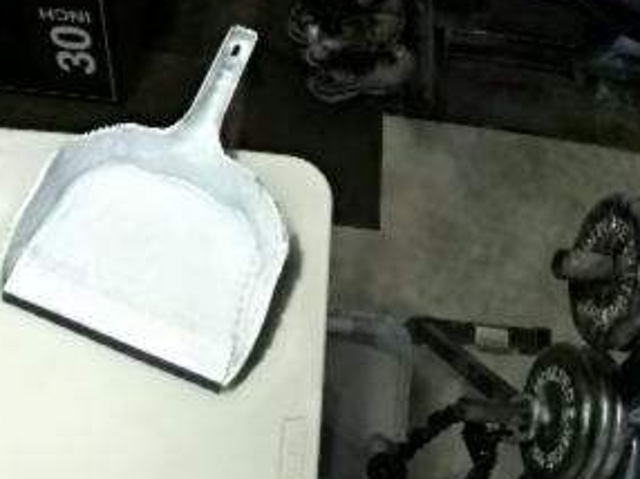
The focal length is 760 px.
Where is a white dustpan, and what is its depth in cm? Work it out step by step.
Position in the image: (108, 204)
Endpoints: (105, 345), (244, 29)
Span in the image = √((244 − 105)² + (345 − 29)²) = 345 px
Physical span ≈ 33.5 cm
Depth = focal length × physical span / span in the image = 760 × 33.5 / 345 = 73.8 cm
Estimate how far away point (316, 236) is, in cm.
74.3
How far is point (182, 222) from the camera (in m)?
0.73
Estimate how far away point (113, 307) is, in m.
0.69
